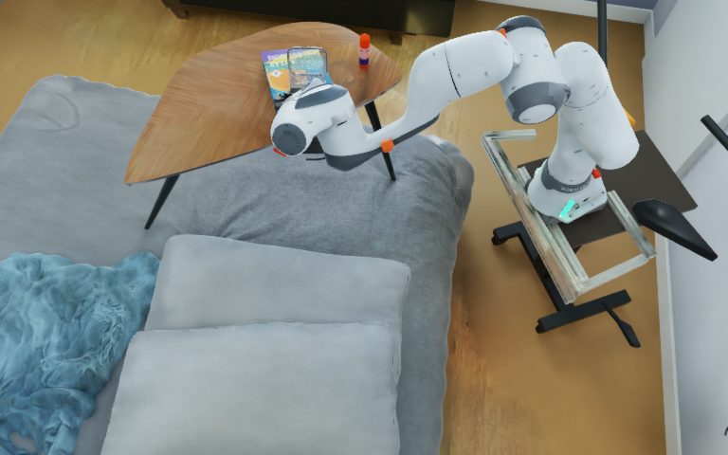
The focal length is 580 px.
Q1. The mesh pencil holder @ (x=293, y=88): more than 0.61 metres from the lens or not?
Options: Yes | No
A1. Yes

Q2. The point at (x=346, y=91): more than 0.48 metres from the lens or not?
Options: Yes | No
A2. Yes

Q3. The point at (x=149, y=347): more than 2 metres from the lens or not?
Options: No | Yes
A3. No

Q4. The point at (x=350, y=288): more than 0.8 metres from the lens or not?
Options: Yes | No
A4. Yes

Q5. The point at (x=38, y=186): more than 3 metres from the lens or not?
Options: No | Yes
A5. No

